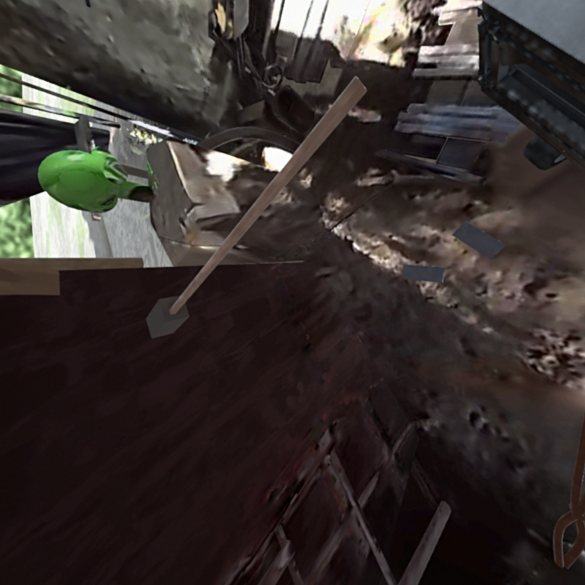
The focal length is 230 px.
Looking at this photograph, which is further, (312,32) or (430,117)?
(312,32)

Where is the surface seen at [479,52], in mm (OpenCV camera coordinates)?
(202, -266, 221)

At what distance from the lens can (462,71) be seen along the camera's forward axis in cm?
44.3

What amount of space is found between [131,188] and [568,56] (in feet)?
2.051

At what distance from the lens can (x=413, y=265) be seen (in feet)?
1.884

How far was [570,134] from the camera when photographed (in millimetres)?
216

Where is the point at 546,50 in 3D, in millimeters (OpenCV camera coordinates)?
(200, -195, 161)

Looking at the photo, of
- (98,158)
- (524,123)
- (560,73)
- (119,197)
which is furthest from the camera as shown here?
(119,197)

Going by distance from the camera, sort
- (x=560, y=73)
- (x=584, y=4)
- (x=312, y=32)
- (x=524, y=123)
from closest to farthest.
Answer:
(x=584, y=4) → (x=560, y=73) → (x=524, y=123) → (x=312, y=32)

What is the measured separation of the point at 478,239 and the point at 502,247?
0.142 feet

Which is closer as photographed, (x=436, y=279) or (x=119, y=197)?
(x=119, y=197)

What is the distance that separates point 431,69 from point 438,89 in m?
0.051

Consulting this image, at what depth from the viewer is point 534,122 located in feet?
0.789

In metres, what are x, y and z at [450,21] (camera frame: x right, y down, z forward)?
(0.347, -0.610, 0.443)

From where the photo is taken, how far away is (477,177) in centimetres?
46.2

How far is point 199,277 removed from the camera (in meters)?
0.244

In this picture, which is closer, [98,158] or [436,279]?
[98,158]

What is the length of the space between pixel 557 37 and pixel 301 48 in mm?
684

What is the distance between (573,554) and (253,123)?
1.272 meters

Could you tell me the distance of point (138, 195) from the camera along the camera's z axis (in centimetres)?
47.1

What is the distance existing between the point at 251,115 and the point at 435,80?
0.517 metres

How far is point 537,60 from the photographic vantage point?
0.176 m

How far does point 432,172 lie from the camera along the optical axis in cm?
51.6
